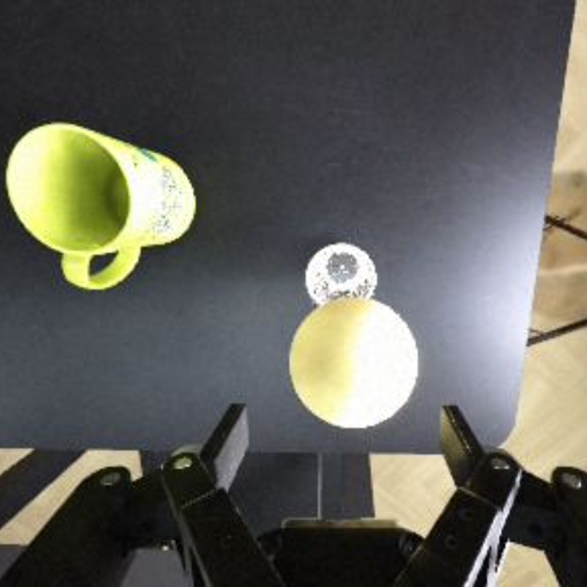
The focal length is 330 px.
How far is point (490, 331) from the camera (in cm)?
34.3
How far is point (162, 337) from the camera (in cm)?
34.8
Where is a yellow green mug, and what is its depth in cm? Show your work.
Location: (56, 196)
Edge pixels: (37, 238), (145, 151)
Size in pixels = sqrt((145 - 37)^2 + (238 - 151)^2) = 139 px
Actual size ≈ 9.7 cm
Distance = focal length * actual size / size in pixels = 330 * 9.7 / 139 = 23.0 cm
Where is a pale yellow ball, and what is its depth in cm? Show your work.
Location: (341, 371)
Edge pixels: (353, 297), (353, 427)
Size in pixels = 427 - 297 = 130 px
Actual size ≈ 6.8 cm
Distance = focal length * actual size / size in pixels = 330 * 6.8 / 130 = 17.3 cm
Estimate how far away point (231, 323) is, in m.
0.344
